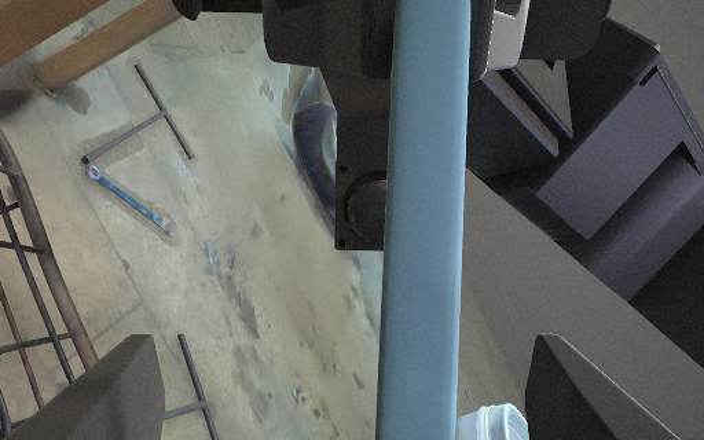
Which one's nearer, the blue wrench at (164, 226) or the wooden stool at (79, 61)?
That would be the wooden stool.
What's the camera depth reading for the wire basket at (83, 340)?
36.8 centimetres, roughly.
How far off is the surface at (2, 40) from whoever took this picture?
About 55.7 centimetres from the camera.
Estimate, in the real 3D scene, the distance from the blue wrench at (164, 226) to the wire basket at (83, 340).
~61.6 centimetres
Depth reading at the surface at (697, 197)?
Depth: 44.0 centimetres.
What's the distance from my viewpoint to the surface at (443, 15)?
7.7 centimetres from the camera.
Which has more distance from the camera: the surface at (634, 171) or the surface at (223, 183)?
I'd go with the surface at (223, 183).
